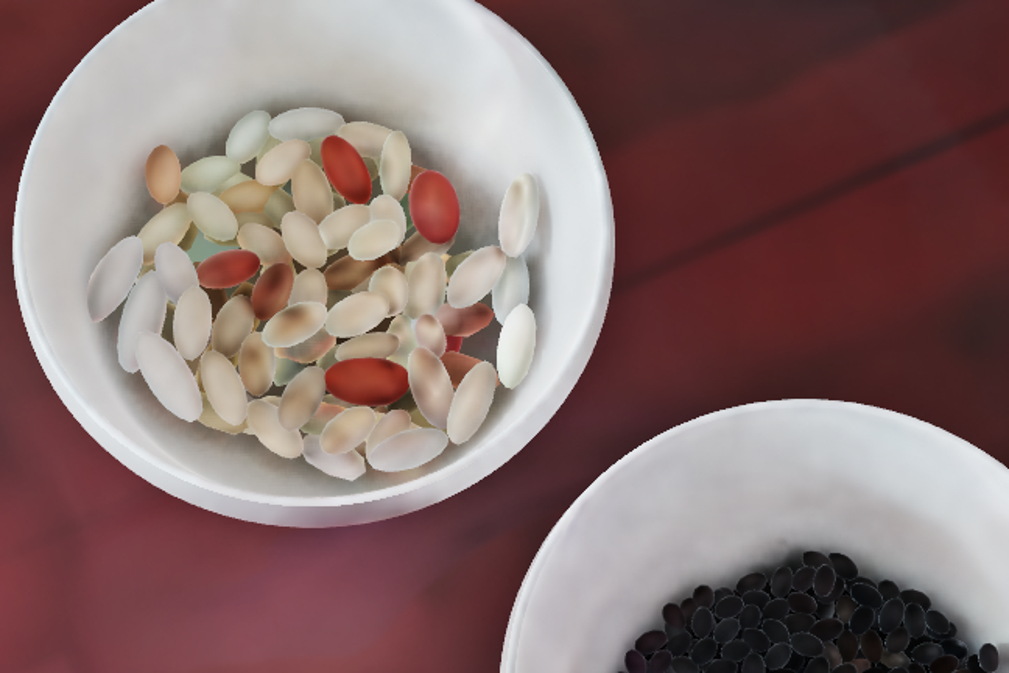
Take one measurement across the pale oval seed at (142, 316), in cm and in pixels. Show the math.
True size ≈ 2.3 cm
Endpoints: (129, 372), (154, 271)
Apparent size = √((154 - 129)² + (372 - 271)²) = 104 px
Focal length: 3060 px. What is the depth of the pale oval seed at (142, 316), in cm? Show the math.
Distance = focal length × true size / apparent size = 3060 × 2.3 / 104 = 67.7 cm
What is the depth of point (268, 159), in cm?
65.5
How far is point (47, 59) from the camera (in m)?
0.693
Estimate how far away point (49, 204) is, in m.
0.629
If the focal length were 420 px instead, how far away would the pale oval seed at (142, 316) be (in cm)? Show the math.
Distance = focal length × true size / apparent size = 420 × 2.3 / 104 = 9.3 cm
